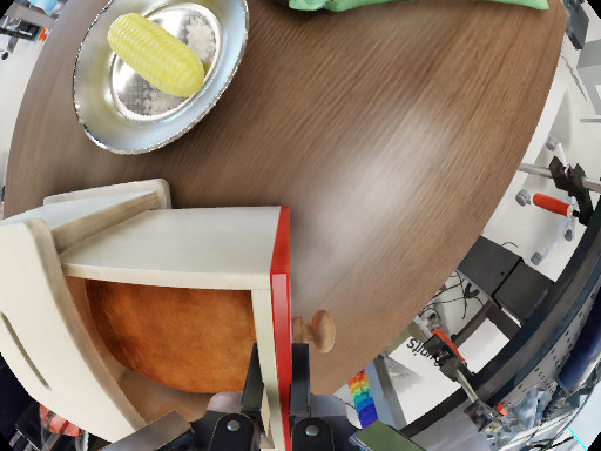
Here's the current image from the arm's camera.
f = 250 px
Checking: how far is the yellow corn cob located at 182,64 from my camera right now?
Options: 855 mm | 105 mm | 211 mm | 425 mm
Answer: 105 mm
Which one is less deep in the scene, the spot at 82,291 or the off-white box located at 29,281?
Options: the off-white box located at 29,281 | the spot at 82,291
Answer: the off-white box located at 29,281
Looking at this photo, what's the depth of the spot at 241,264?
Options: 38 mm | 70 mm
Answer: 70 mm
